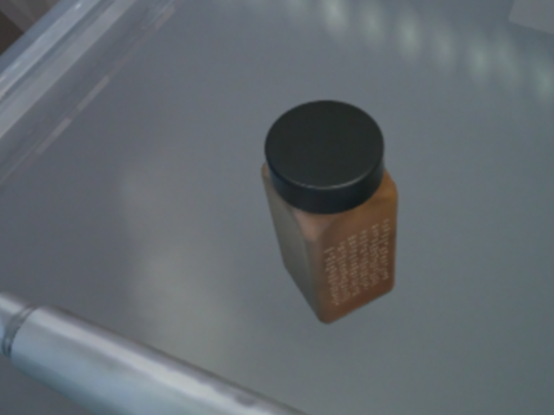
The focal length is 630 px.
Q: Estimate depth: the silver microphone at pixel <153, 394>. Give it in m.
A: 0.241 meters.
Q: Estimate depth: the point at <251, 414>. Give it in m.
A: 0.232 meters.
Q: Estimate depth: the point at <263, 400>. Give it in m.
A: 0.239 meters.
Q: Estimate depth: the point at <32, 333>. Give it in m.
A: 0.263 meters.
